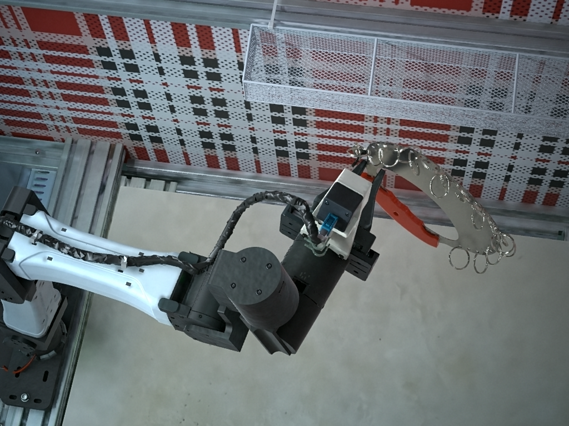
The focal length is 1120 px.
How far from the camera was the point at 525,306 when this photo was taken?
5.086ft

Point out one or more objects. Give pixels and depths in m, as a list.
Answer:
- keyring (466, 211): 1.094 m

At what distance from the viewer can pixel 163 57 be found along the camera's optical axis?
143.6cm

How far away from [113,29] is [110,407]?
513mm

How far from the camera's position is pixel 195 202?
164.4cm

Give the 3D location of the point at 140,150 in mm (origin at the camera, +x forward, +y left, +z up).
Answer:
(1702, 219, 95)

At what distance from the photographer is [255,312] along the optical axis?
3.251 feet

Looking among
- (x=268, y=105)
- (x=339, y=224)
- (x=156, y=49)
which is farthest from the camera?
(x=268, y=105)

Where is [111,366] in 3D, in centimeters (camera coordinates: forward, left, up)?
(154.8, 24.0, -21.4)

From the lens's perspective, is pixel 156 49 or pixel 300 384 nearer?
pixel 156 49

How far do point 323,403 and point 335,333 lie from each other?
10.1 centimetres

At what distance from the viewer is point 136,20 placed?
136.3 centimetres

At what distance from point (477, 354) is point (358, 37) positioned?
1.681 feet

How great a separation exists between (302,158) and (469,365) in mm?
385

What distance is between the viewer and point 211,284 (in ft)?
3.277

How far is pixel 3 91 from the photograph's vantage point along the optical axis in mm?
1593

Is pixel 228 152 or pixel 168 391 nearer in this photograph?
pixel 168 391

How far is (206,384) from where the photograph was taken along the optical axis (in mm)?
1531
